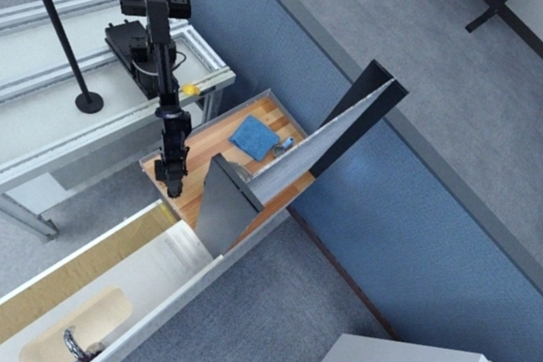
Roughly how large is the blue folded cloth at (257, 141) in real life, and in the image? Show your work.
True size ≈ 10.5 cm
Endpoints: (239, 127), (269, 150)
Apparent size = √((269 − 239)² + (150 − 127)²) = 38 px
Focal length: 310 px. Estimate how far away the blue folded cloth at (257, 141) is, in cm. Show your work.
Depth = focal length × true size ÷ apparent size = 310 × 10.5 ÷ 38 = 85.7 cm
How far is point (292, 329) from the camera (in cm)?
121.2
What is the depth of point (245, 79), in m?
1.105
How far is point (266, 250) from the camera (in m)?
1.305
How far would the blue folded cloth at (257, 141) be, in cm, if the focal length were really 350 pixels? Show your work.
Depth = focal length × true size ÷ apparent size = 350 × 10.5 ÷ 38 = 96.7 cm
